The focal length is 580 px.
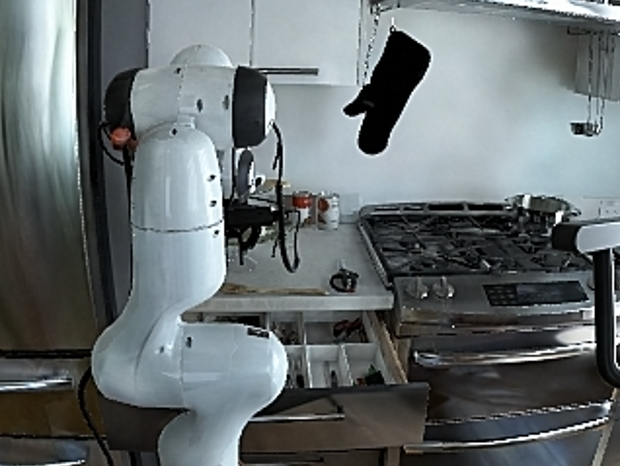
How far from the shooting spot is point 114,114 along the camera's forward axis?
0.659 m

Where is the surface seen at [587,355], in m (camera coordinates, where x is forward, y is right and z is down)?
(1.525, 0.800, 0.363)

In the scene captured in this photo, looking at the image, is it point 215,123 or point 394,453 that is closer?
point 215,123

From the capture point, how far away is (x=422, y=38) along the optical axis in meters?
1.881

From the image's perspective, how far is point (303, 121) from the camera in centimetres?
195.1

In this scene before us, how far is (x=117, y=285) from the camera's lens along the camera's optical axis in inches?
51.76

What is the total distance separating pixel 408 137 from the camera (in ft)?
6.529

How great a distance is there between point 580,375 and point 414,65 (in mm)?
1019

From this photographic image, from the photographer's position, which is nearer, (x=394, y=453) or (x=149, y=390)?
(x=149, y=390)

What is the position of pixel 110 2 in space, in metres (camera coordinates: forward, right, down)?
(1.148, -0.443, -0.493)

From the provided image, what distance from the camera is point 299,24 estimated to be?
60.47 inches

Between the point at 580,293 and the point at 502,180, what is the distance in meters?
0.716

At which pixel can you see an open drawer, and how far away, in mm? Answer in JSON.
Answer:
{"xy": [373, 427], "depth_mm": 1158}

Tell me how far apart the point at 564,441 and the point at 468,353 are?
0.555m

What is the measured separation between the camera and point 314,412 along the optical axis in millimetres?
1135

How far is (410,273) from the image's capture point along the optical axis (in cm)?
148.8

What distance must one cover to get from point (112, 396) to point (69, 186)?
563 mm
